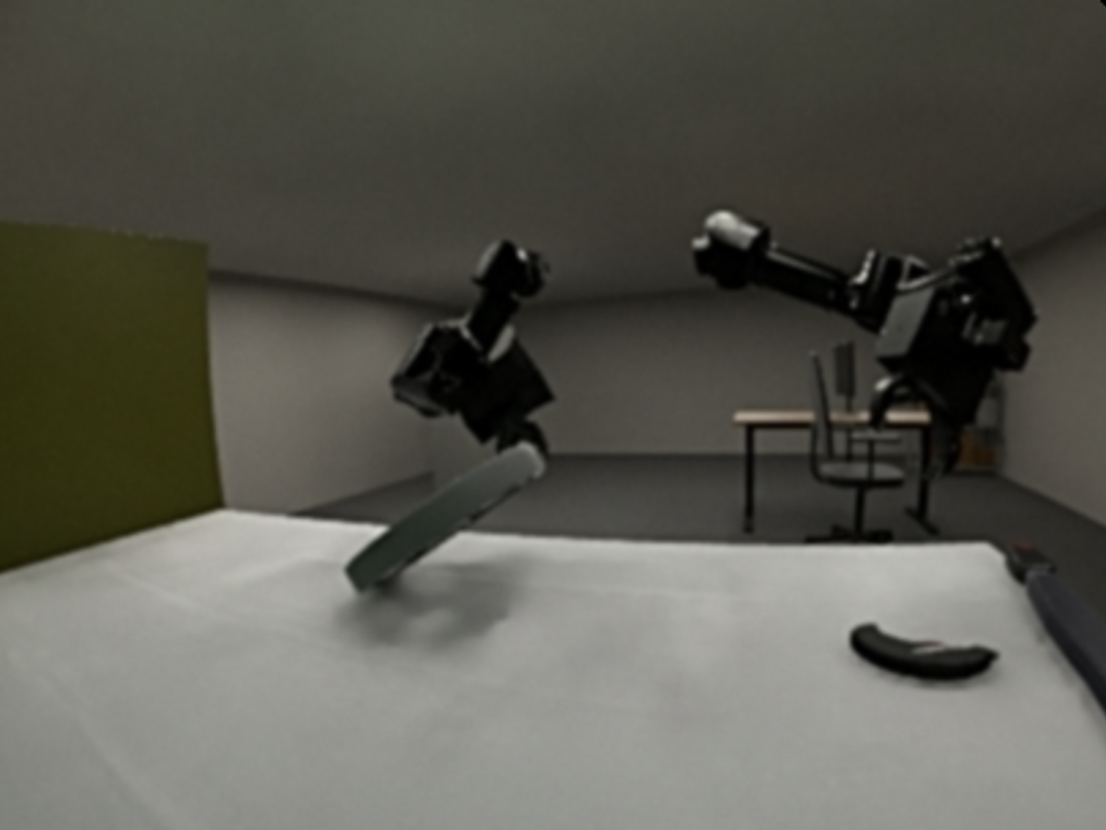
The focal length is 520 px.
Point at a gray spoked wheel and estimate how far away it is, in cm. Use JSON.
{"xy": [372, 563], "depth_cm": 53.5}
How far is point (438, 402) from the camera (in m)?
0.785
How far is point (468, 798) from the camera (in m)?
0.292
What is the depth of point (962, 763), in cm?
21.7
